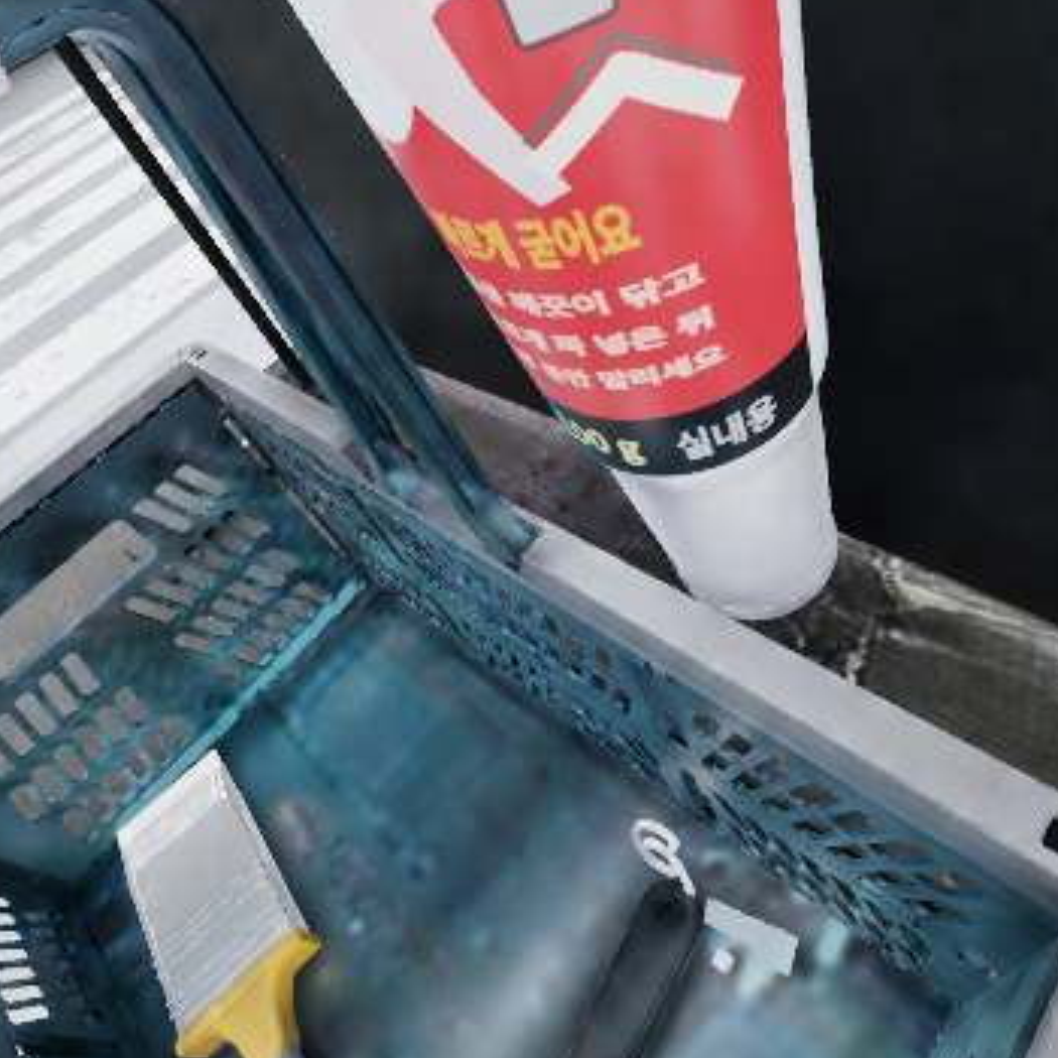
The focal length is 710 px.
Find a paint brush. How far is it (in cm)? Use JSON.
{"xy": [240, 983], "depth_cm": 24.2}
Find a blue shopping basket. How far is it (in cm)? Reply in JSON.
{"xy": [524, 787], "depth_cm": 27.2}
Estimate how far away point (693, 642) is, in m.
0.125
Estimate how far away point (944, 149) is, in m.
0.163
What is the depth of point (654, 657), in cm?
13.9
